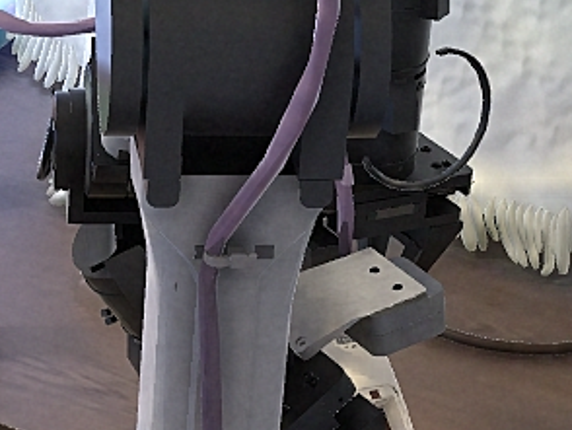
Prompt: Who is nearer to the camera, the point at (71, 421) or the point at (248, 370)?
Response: The point at (248, 370).

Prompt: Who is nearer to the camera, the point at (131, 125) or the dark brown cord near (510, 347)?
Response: The point at (131, 125).

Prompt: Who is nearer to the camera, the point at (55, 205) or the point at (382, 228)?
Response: The point at (382, 228).

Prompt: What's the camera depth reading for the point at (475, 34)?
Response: It's 1.65 meters away.

